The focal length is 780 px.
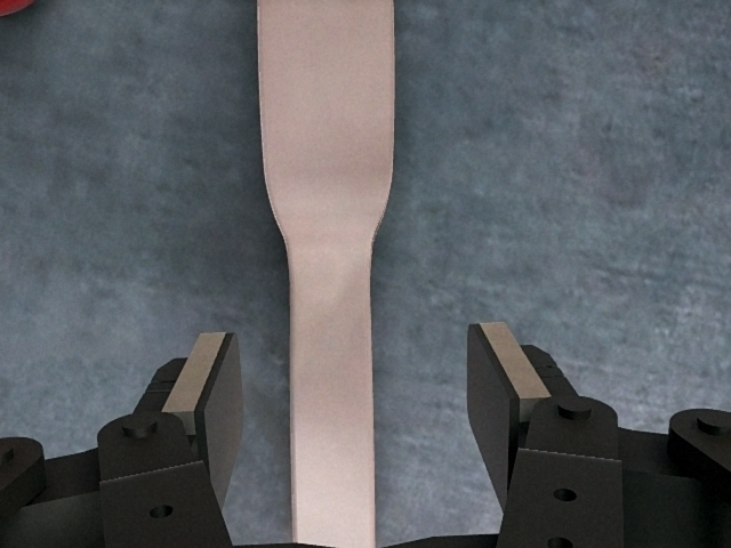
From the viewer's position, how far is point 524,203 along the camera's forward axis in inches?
9.85

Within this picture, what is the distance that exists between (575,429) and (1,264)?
0.198 meters

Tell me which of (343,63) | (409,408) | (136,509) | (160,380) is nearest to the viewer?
(136,509)

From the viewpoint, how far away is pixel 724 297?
0.250m

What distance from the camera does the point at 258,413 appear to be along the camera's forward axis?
0.801 ft

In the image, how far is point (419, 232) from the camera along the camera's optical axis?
0.249 m

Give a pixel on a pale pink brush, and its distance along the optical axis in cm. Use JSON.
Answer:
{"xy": [332, 453], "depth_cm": 20.6}

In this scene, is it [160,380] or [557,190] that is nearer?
[160,380]

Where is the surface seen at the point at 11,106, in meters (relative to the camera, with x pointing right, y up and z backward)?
(-0.112, 0.053, -0.248)

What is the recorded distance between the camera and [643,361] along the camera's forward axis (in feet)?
0.815

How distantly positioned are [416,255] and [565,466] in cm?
16.0

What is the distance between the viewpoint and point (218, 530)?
81mm

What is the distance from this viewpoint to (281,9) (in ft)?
0.722

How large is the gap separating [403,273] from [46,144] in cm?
12.0

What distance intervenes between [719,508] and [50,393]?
20.0 centimetres

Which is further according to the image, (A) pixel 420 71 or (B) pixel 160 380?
(A) pixel 420 71

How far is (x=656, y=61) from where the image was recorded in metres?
0.254

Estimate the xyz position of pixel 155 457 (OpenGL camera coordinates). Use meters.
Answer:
(-0.028, -0.025, -0.105)
